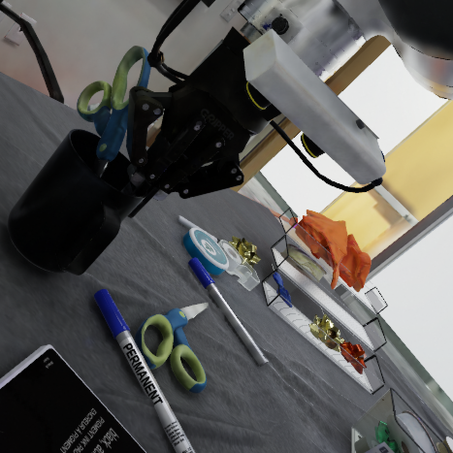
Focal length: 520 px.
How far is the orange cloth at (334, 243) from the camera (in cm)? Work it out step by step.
Actual size ≈ 14.4 cm
Opposite edges: (318, 212), (355, 282)
Size in pixels = √((355 - 318)² + (282 - 212)²) = 79 px
Depth = focal length · actual size / size in pixels = 520 · 14.4 / 79 = 94.8 cm
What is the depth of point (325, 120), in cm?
32.6
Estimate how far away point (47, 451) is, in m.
0.30
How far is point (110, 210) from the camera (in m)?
0.40
